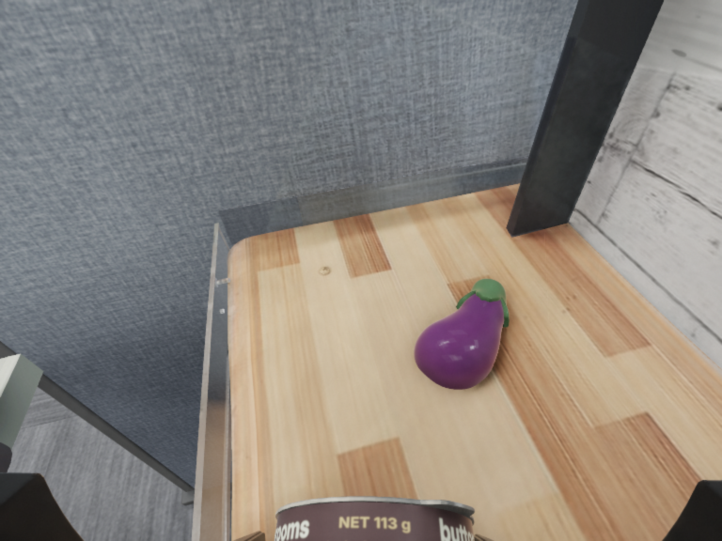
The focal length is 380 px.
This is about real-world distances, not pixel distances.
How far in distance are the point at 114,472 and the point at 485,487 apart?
85.6 centimetres

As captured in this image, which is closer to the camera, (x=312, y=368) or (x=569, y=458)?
(x=569, y=458)

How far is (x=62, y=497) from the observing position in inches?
28.41

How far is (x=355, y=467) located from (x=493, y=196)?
23.5cm

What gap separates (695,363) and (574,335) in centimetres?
5.8

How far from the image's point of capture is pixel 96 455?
0.772 metres

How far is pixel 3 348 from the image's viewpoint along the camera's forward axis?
358 millimetres

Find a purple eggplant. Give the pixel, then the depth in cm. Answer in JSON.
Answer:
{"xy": [448, 341], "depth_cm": 19.3}

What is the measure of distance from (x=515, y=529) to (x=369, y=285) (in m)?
0.148

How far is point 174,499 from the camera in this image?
0.708 metres

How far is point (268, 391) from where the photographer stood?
20.1cm

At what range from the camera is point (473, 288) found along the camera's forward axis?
0.773ft

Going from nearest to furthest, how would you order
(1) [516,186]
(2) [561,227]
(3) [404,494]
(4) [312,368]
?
(3) [404,494] → (4) [312,368] → (2) [561,227] → (1) [516,186]

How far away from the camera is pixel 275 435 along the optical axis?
185 mm

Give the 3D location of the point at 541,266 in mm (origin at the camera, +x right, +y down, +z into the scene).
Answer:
(122, -3, 254)

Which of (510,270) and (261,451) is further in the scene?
(510,270)

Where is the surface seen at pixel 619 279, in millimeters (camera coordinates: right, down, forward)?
(166, 6, 242)

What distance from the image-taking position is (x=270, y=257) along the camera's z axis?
275 millimetres
